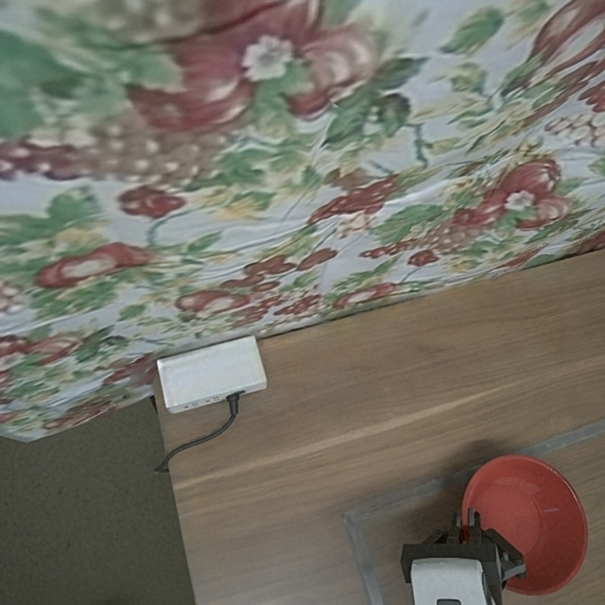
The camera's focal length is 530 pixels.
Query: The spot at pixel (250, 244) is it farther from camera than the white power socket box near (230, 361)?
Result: no
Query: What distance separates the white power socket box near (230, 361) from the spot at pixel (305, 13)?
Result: 52.6cm
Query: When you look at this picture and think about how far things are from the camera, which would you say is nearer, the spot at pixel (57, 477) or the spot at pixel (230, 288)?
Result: the spot at pixel (230, 288)
